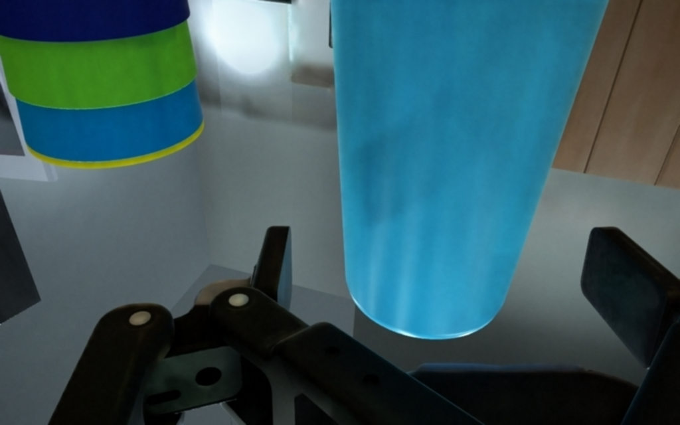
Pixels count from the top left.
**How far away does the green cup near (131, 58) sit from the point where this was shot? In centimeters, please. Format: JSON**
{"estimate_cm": 23.3}

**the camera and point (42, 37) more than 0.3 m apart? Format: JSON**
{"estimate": false}

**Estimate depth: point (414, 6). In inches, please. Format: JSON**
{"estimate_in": 4.3}

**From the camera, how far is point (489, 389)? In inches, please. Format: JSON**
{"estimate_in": 3.5}

